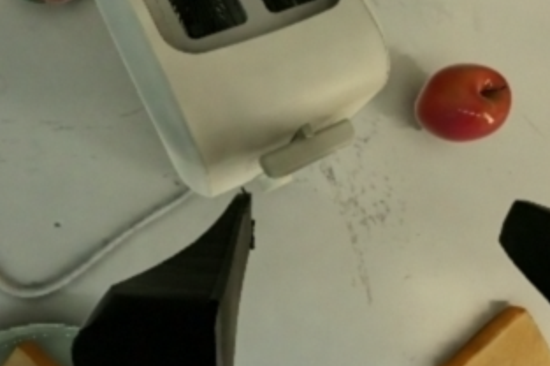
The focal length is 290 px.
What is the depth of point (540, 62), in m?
0.38
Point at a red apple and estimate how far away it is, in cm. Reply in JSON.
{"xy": [471, 99], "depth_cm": 26.1}
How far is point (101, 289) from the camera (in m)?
0.24
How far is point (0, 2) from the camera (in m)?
0.28
